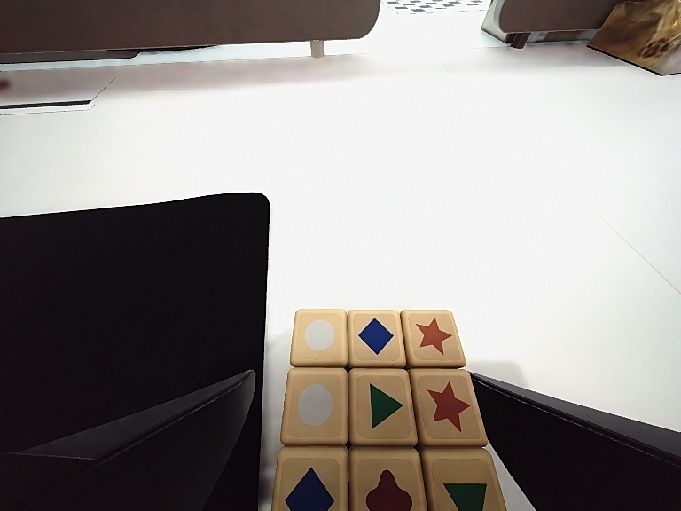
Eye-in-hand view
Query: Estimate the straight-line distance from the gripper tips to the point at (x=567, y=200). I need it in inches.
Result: 9.4in.
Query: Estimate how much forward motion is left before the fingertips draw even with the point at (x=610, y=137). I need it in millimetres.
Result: 140mm.
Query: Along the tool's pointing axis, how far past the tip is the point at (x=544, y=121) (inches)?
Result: 6.2in.
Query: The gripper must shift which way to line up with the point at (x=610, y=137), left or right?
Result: Right.
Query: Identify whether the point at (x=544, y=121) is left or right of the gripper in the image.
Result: Right.
